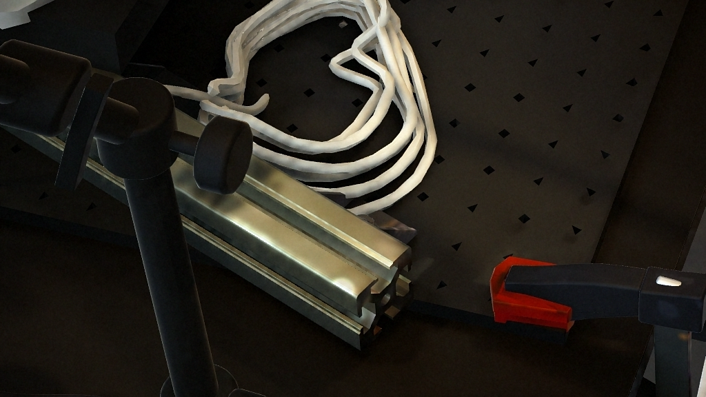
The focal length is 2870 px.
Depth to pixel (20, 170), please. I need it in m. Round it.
1.4m
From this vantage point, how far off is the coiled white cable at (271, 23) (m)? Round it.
1.4m
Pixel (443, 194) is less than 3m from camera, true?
yes
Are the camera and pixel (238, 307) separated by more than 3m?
no
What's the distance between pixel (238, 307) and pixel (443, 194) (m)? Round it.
0.1m
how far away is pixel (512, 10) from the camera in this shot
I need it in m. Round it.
1.5m
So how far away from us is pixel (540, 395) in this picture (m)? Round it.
1.3m
